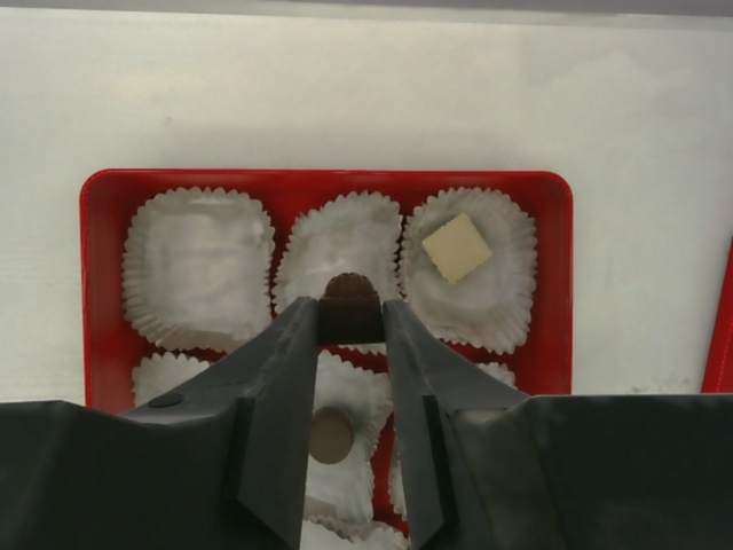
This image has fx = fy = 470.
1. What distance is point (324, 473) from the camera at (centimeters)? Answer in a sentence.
I'd estimate 25.5 cm.
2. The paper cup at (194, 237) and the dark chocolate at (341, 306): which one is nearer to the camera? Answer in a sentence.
It's the dark chocolate.
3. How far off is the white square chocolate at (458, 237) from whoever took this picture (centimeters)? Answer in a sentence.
The white square chocolate at (458, 237) sits about 24.1 cm away.
